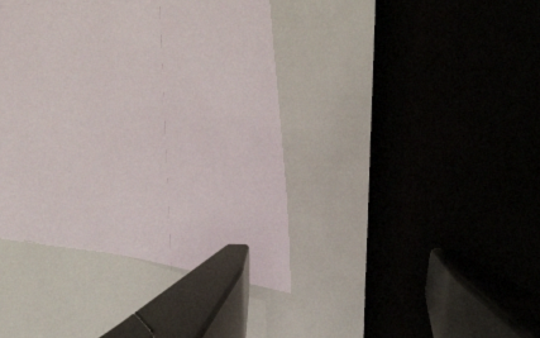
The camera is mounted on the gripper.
Give me the range from the camera to pixel (x=337, y=165). Use a full sentence. The range from the camera to pixel (x=337, y=165) is 12.0 centimetres.
I'd like to know the distance between pixel (x=491, y=131) and pixel (x=479, y=258). Use a full sentence. The direct distance between pixel (x=491, y=131) and pixel (x=479, y=258) works out to 2.7 centimetres.
In three-dimensional space, how far apart are pixel (x=381, y=251) and pixel (x=337, y=165)? Tell me briefly. Straight-line distance, pixel (x=381, y=251) to pixel (x=337, y=165): 2.3 centimetres.
distance from camera to pixel (x=458, y=194)? Use a full sentence. Pixel (x=458, y=194) appears at a camera distance of 12.0 centimetres.
Find the distance between pixel (x=381, y=251) and the camera. Use a full sentence. Pixel (x=381, y=251) sits 12.9 centimetres from the camera.
What's the depth to pixel (x=533, y=152)? Use a full sentence. From where the picture was taken, pixel (x=533, y=152) is about 11.2 centimetres away.
what depth is pixel (x=520, y=152) at
Use a full sentence. In camera coordinates, pixel (x=520, y=152) has a depth of 11.3 centimetres.
